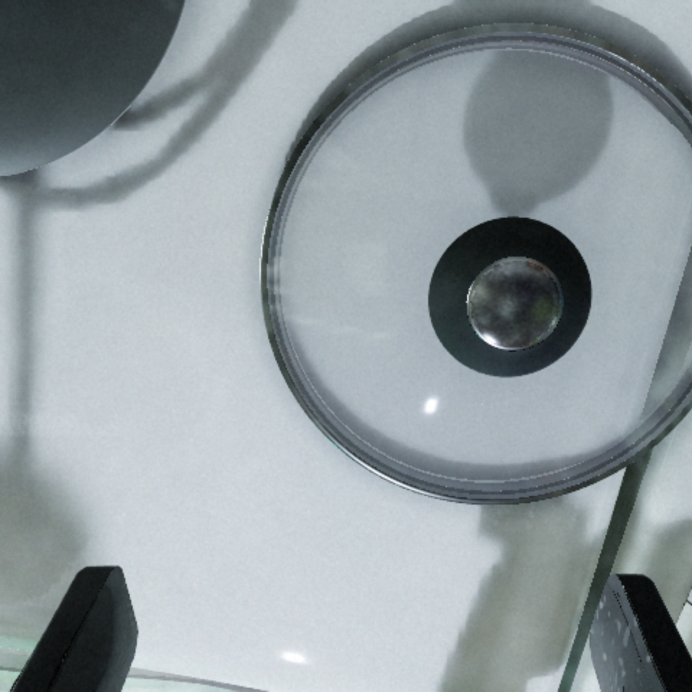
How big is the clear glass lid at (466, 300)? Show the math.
Real size ≈ 18.9 cm
Edges: (328, 439), (679, 88)
Apparent size = √((679 - 328)² + (439 - 88)²) = 496 px
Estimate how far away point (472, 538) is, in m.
0.276
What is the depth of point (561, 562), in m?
0.275
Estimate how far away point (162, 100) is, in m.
0.237
